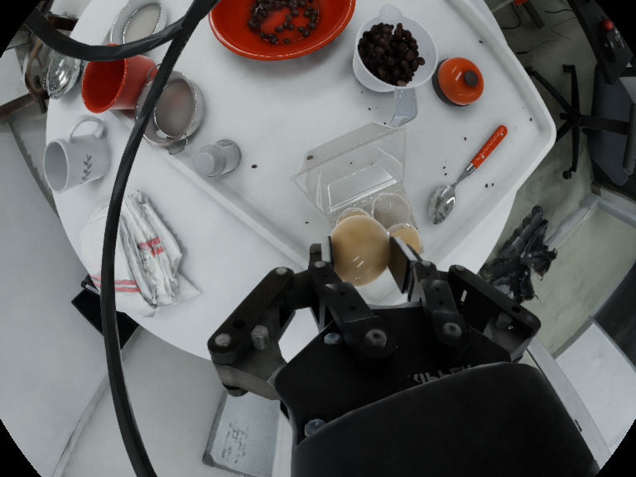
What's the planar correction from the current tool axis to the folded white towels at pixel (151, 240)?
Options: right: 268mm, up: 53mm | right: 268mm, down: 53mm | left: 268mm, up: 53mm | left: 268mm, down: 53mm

left: 268mm, down: 53mm

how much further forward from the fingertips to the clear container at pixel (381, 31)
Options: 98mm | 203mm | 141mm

98mm

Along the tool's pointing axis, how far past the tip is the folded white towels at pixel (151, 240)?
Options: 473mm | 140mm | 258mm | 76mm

140mm

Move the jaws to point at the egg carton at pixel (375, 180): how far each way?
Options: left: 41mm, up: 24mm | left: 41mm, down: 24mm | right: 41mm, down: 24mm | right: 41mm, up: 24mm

right: 41mm, up: 24mm

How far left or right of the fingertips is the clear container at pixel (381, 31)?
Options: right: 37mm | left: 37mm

right: 37mm

